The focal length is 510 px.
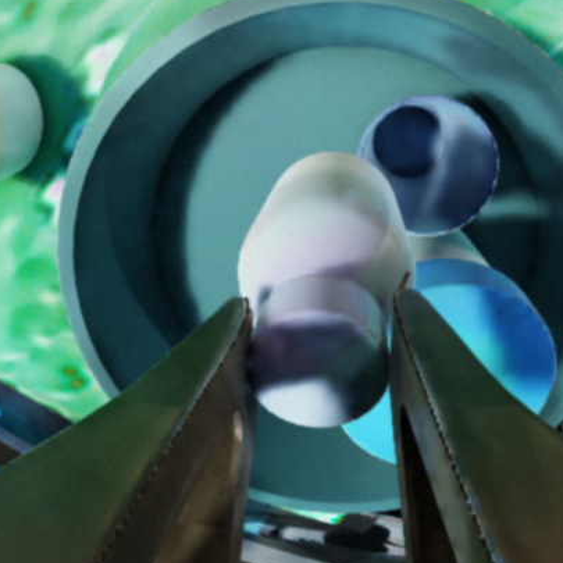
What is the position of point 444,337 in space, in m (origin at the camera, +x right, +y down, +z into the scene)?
(0.020, 0.007, 0.062)

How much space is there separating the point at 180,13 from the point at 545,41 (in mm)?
194

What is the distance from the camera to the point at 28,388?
357 millimetres

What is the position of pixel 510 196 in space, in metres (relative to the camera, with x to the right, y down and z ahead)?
(0.123, -0.043, 0.253)

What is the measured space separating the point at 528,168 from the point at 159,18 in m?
0.213

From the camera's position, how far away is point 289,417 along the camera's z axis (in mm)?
76

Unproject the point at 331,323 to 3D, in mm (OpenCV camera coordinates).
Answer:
(7, 6, 68)

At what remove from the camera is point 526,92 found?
186mm

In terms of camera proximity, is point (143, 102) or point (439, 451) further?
point (143, 102)

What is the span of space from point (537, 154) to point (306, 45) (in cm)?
12.7

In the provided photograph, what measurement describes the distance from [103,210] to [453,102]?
16.3 cm

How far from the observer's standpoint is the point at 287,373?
72 millimetres

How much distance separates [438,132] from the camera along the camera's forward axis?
242mm

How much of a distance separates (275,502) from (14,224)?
0.229 m

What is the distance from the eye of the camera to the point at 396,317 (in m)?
0.071

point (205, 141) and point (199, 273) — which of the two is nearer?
point (205, 141)

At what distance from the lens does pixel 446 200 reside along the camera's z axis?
0.213m

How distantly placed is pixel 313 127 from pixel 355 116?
0.072ft

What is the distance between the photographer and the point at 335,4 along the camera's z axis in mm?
168

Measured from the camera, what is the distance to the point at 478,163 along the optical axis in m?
0.198

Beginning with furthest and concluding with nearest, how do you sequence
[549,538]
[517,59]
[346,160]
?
1. [517,59]
2. [346,160]
3. [549,538]

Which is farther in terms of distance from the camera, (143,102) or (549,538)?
(143,102)

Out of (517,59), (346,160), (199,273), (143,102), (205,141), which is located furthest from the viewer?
(199,273)
